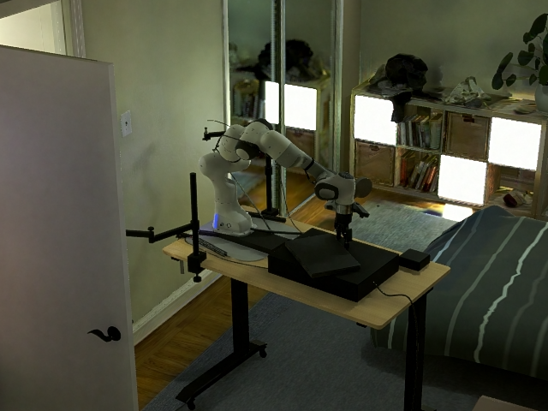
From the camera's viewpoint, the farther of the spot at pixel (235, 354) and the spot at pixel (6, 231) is the spot at pixel (235, 354).
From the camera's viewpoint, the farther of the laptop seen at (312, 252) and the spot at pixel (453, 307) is the spot at pixel (453, 307).
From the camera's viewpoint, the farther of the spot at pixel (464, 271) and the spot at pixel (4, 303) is the spot at pixel (464, 271).
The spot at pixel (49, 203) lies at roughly 405 cm from the camera.
